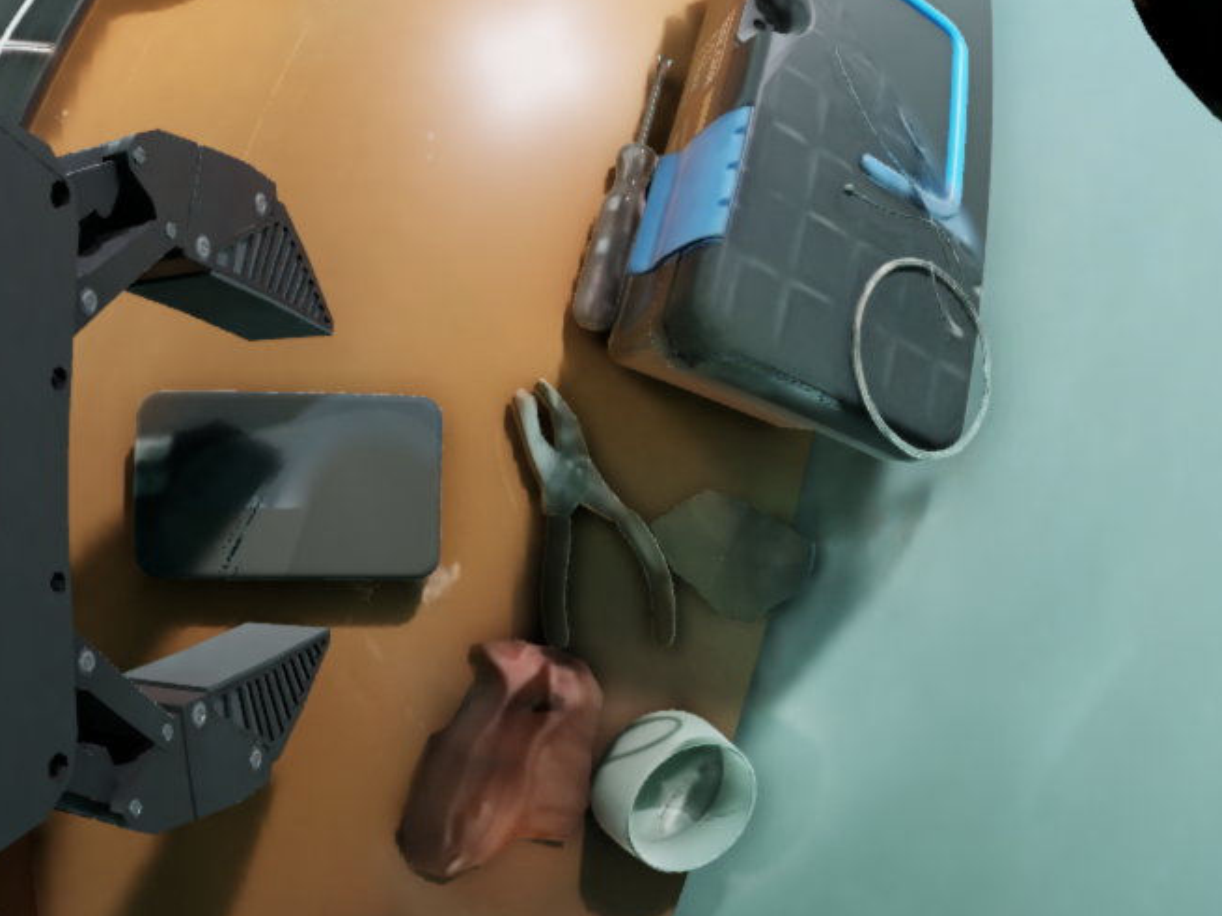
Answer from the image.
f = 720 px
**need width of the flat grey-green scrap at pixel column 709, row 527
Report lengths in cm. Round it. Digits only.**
4

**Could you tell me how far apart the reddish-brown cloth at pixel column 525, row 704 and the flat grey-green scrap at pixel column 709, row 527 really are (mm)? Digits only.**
102

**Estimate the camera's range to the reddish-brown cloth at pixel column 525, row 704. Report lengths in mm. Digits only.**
256

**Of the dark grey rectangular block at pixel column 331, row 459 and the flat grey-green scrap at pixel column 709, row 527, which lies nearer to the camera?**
dark grey rectangular block

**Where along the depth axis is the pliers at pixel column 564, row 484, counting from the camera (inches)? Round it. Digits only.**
10

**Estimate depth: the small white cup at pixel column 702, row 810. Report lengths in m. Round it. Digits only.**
0.29

